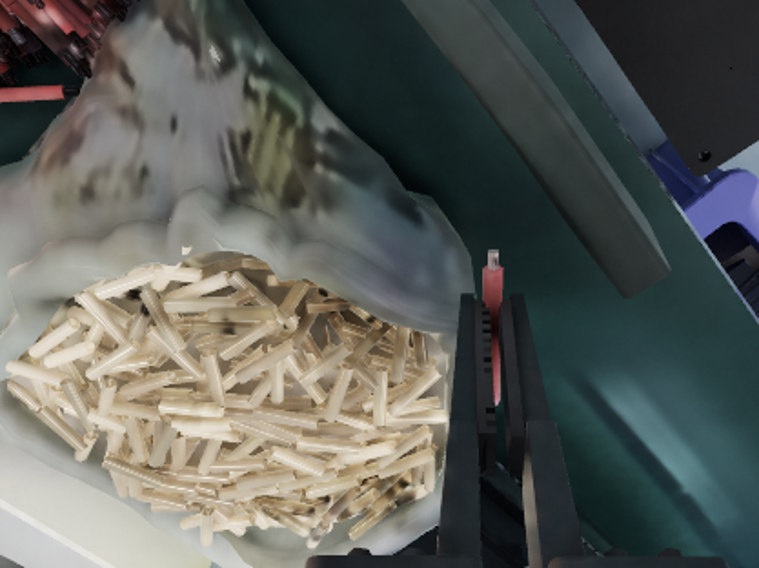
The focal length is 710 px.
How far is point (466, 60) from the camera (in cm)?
21.3
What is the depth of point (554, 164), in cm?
22.6
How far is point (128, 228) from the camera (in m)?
0.207
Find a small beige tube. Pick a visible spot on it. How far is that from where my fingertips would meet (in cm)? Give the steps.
Where the fingertips would meet: pixel (491, 315), depth: about 19.4 cm
Small beige tube: pixel (57, 426), depth: about 24.7 cm
Forward = object depth - fingertip depth = 24.7 - 19.4 = 5.3 cm
Right of the fingertips: about -14.8 cm
Down from the fingertips: about 4.2 cm
Distance = sqrt(forward^2 + right^2 + down^2) = sqrt(5.3^2 + (-14.8)^2 + 4.2^2) = 16.3 cm
